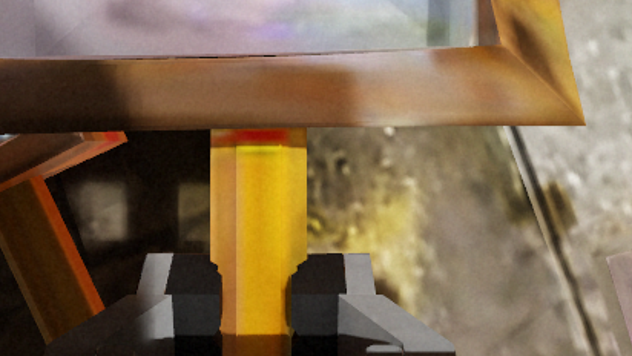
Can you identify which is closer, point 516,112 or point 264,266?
point 516,112

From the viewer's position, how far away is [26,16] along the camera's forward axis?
0.506 ft

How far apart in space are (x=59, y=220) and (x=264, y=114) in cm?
22.2

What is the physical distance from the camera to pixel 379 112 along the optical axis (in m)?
0.139

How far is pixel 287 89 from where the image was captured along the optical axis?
0.142m

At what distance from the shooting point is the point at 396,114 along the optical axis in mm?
139

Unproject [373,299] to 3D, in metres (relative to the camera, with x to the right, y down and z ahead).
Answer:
(0.010, 0.021, 0.174)

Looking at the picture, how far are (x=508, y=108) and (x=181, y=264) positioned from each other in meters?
0.076

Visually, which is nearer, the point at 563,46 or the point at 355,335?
the point at 563,46

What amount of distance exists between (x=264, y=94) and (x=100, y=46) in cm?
3.2

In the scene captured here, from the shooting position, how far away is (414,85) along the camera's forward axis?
0.449 ft

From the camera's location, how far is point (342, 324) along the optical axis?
17.7cm

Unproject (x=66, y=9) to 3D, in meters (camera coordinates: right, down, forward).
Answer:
(-0.039, -0.026, 0.160)

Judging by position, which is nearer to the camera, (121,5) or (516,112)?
(516,112)

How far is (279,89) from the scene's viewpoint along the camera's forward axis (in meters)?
0.143

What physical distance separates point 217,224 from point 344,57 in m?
0.056

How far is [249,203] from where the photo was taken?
0.182 metres
